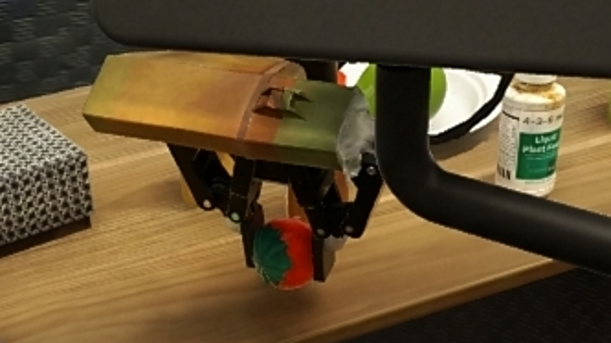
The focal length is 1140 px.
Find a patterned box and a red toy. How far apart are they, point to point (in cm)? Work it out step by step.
Patterned box: at (11, 158), depth ≈ 78.3 cm
Red toy: at (285, 235), depth ≈ 68.9 cm
Offset across the image ≈ 18.9 cm
Depth offset = 78.3 - 68.9 = 9.4 cm
Total distance = sqrt(offset across the image^2 + depth offset^2) = sqrt(18.9^2 + 9.4^2) = 21.1 cm
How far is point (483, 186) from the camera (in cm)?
32.9
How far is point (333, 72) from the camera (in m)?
0.603
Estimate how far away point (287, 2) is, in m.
0.309
